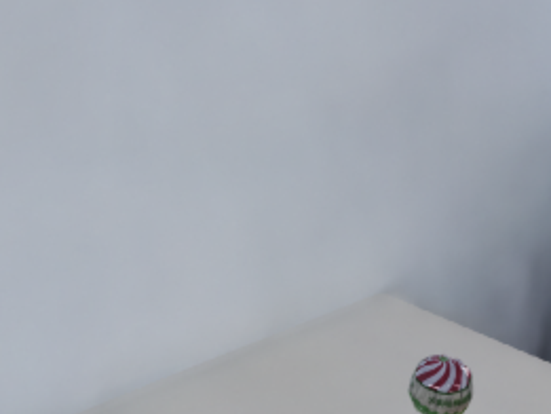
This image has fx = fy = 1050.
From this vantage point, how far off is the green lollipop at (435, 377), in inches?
16.3 inches.

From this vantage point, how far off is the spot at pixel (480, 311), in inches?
52.8 inches.

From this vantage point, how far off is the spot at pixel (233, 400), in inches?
37.2 inches.

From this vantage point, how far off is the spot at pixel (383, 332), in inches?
42.3 inches.

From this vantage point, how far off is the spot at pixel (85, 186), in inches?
34.1 inches.

